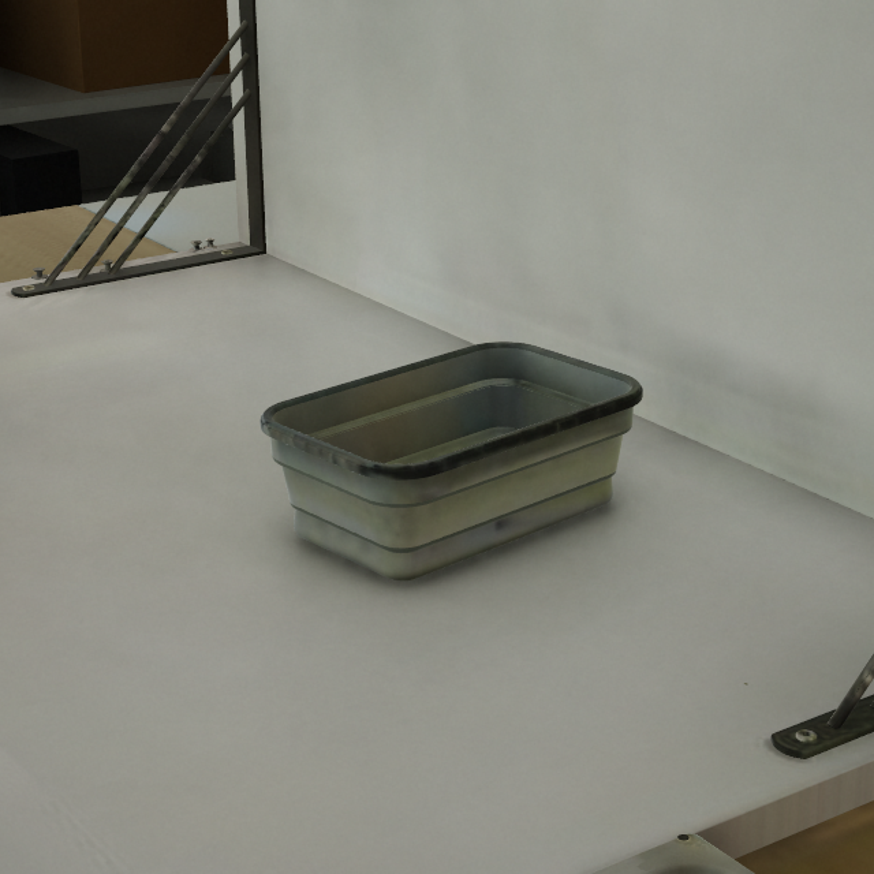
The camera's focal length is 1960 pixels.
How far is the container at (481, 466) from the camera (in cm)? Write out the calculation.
Physical size ≈ 16.7 cm
Edge pixels: (292, 506), (633, 406)
Size in pixels = sqrt((633 - 292)^2 + (506 - 406)^2) = 355 px
Depth = focal length * physical size / size in pixels = 1960 * 16.7 / 355 = 92.2 cm
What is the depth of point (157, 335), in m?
1.23
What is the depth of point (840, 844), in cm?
71.0
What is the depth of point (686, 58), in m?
0.99
